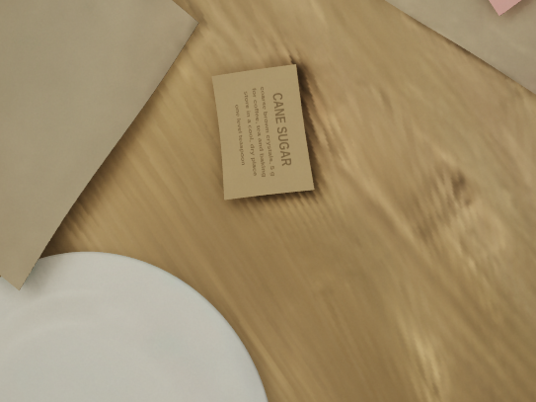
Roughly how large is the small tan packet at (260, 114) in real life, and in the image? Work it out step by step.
Real size ~ 5.9 cm
Edges: (255, 70), (269, 194)
Size in the image = sqrt((269 - 255)**2 + (194 - 70)**2) = 125 px
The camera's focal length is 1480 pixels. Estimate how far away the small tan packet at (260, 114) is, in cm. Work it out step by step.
Distance = focal length * real size / size in the image = 1480 * 5.9 / 125 = 69.9 cm
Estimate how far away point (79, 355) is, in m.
0.718
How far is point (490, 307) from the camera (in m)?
0.679
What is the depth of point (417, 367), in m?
0.687
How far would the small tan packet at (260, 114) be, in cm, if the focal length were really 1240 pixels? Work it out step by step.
Distance = focal length * real size / size in the image = 1240 * 5.9 / 125 = 58.5 cm
